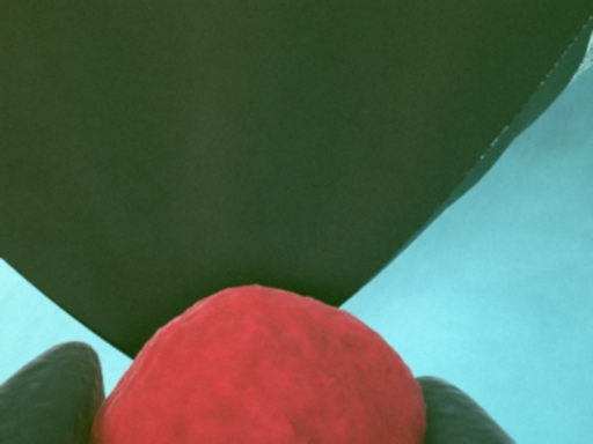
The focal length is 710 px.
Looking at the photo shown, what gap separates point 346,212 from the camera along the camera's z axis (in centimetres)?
7.7

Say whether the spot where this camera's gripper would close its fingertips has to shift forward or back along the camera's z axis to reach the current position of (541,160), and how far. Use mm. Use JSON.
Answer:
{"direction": "forward", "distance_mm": 181}

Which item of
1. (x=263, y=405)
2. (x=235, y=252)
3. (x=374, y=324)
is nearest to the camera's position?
(x=263, y=405)

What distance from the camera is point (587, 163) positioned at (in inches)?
9.57

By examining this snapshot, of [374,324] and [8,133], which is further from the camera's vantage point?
[374,324]

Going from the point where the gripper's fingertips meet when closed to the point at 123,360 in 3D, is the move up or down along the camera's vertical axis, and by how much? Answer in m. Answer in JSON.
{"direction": "down", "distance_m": 0.042}

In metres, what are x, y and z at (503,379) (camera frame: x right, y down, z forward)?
(0.060, 0.046, 0.209)

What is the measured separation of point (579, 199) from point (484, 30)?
0.169 meters

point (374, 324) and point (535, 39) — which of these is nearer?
point (535, 39)

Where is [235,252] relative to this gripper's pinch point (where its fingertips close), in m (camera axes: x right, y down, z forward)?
(-0.002, -0.013, 0.000)

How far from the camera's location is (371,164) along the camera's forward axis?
0.079 metres

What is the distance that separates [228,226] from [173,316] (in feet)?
0.038

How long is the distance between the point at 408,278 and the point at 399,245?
0.177m

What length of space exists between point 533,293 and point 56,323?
9.00 inches

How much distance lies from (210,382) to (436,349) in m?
0.182

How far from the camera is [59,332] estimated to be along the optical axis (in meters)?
0.340

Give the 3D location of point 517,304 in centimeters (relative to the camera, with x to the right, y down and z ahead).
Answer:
(6.9, 2.6, 22.3)

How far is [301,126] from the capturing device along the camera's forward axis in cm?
7.7

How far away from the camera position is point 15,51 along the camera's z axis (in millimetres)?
82

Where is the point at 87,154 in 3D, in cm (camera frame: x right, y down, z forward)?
(-2.2, -0.7, 7.6)

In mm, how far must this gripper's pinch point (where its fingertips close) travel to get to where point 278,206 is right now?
18

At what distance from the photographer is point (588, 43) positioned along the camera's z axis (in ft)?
0.336

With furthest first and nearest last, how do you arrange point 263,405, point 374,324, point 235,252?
point 374,324 → point 235,252 → point 263,405

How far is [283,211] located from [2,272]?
1.218 feet

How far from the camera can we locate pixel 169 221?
7.6 centimetres

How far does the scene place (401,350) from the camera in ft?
0.767
